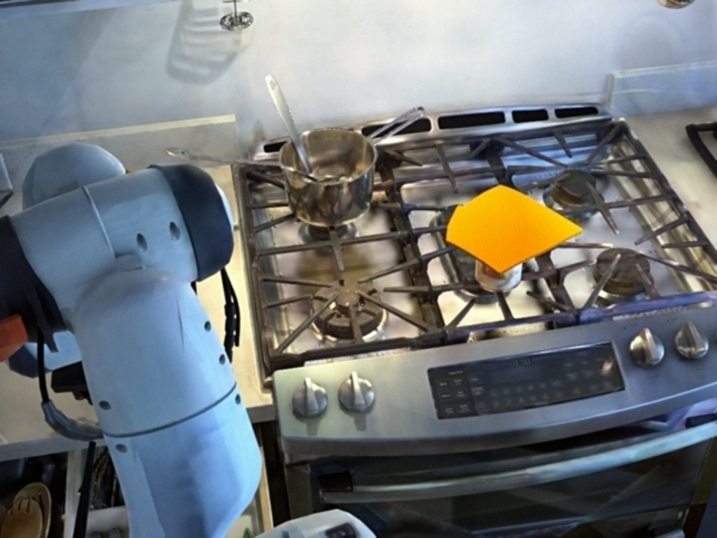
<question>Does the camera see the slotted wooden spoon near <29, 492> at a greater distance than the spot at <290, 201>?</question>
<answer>No</answer>
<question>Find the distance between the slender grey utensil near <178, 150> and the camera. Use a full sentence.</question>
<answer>The camera depth at the slender grey utensil near <178, 150> is 5.3ft.</answer>
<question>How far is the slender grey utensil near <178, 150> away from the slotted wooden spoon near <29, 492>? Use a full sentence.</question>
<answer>The distance from the slender grey utensil near <178, 150> to the slotted wooden spoon near <29, 492> is 1.9ft.</answer>
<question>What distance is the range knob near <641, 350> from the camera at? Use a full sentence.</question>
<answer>By my estimate, the range knob near <641, 350> is 4.9ft from the camera.</answer>
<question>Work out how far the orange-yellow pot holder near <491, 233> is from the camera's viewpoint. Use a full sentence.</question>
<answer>From where the picture was taken, the orange-yellow pot holder near <491, 233> is about 4.9ft away.</answer>
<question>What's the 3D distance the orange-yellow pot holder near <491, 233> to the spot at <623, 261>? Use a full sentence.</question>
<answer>The real-world distance between the orange-yellow pot holder near <491, 233> and the spot at <623, 261> is approximately 1.0ft.</answer>
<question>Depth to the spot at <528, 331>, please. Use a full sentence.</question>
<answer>The camera's distance to the spot at <528, 331> comes out to 5.3ft.</answer>
